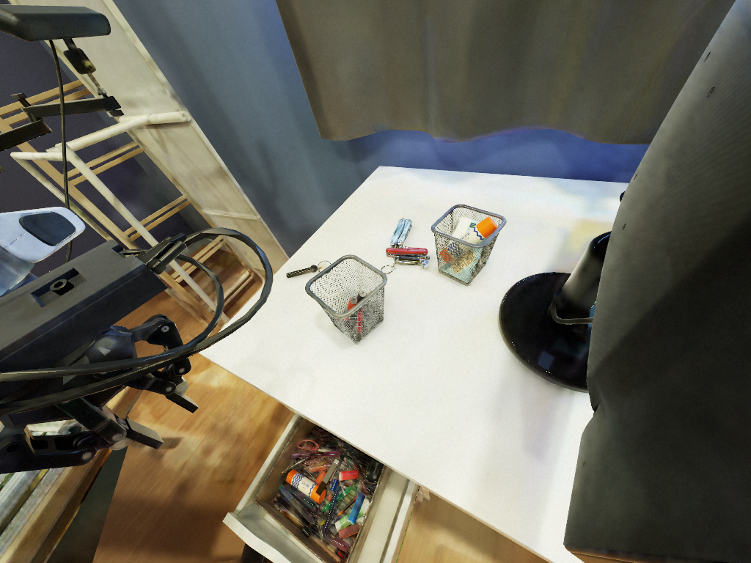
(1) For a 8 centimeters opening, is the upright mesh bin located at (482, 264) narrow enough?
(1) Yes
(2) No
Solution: (2)
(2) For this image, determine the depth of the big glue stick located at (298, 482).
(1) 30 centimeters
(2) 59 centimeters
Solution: (2)
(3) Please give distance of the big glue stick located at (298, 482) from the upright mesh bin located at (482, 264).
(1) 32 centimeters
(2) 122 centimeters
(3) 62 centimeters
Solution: (3)
